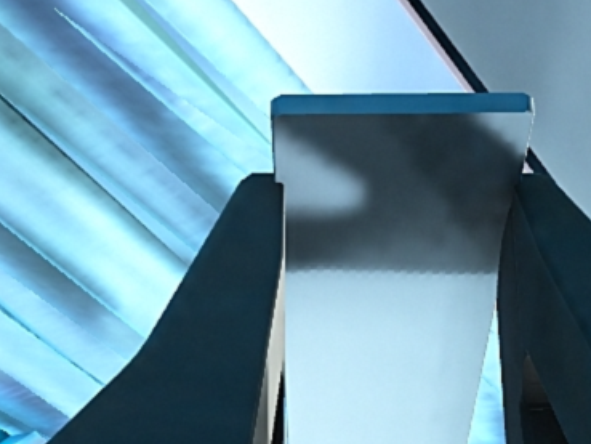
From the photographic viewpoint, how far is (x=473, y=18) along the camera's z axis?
17.2 centimetres

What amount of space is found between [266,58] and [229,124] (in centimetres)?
2.2

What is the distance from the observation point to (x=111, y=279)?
0.879ft

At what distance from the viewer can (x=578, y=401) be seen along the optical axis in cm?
10.4

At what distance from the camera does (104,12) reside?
0.194m

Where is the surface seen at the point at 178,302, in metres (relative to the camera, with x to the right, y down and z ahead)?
(-0.007, 0.005, 0.105)

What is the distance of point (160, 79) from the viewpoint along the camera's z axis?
206 mm

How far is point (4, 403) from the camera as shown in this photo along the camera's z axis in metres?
0.325

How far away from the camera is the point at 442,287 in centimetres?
14.2

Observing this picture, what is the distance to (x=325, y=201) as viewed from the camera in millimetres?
129

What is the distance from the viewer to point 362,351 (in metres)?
0.154

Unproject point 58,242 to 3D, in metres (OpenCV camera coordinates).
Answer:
(-0.037, 0.003, 0.258)

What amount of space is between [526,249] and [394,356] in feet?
0.120

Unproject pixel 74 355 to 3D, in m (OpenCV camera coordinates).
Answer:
(-0.040, 0.024, 0.301)
